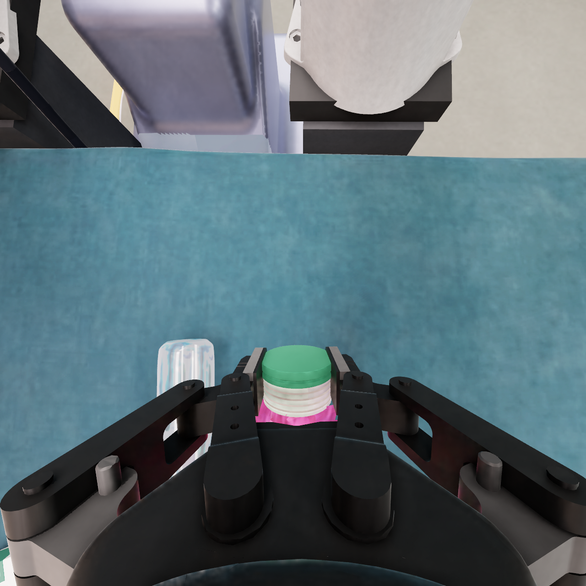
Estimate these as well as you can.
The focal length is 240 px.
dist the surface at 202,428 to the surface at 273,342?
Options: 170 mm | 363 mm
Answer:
170 mm
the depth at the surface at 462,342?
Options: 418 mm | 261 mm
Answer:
261 mm
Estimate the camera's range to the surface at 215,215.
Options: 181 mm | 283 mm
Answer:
283 mm
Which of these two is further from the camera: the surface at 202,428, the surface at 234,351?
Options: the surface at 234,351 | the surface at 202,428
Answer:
the surface at 234,351
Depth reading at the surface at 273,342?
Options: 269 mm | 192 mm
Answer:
269 mm
